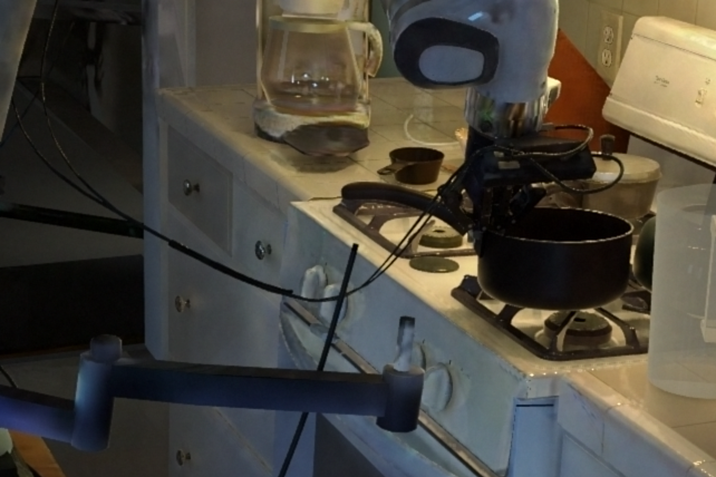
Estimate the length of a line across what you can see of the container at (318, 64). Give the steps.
True size: about 19.3 cm
Opposite edges: (262, 62), (379, 67)
Size in the image = sqrt((379 - 262)^2 + (67 - 62)^2) = 117 px
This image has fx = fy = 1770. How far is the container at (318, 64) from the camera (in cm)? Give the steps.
Depth = focal length * true size / size in the image = 1770 * 19.3 / 117 = 292.0 cm
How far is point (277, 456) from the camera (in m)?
2.670
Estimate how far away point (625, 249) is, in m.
2.068
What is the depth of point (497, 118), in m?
1.940
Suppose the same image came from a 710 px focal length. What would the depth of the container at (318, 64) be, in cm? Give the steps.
Depth = focal length * true size / size in the image = 710 * 19.3 / 117 = 117.1 cm
